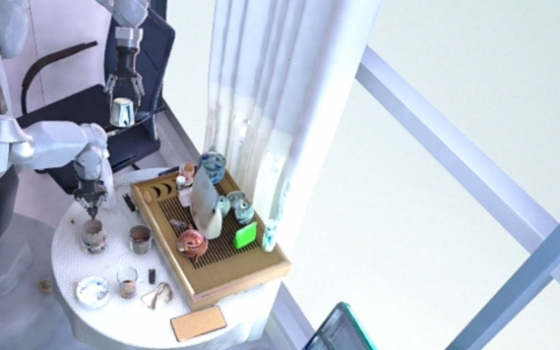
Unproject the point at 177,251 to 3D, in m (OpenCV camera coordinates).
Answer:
(-0.305, 0.226, 1.654)

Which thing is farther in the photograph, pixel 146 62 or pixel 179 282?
pixel 146 62

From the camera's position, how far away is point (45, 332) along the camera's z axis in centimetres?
199.6

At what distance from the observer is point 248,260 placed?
168.1 cm

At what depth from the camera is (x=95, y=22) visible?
93.92 inches

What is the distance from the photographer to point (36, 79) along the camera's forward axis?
7.913 ft

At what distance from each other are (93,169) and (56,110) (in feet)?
3.75

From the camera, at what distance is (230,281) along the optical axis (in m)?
1.62

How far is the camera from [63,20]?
7.525 feet

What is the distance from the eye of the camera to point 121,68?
1583mm

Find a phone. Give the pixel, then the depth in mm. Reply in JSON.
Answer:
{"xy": [186, 322], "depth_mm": 1560}

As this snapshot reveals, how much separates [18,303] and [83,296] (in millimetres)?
508

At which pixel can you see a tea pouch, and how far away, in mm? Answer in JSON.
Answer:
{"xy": [207, 219], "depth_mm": 1646}

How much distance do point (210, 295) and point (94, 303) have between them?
0.32 metres

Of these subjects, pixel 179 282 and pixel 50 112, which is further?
pixel 50 112

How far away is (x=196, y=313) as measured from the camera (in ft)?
5.21

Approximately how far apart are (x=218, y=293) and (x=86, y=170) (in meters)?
0.51

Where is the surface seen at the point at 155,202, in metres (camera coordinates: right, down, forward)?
(-0.395, 0.086, 1.767)
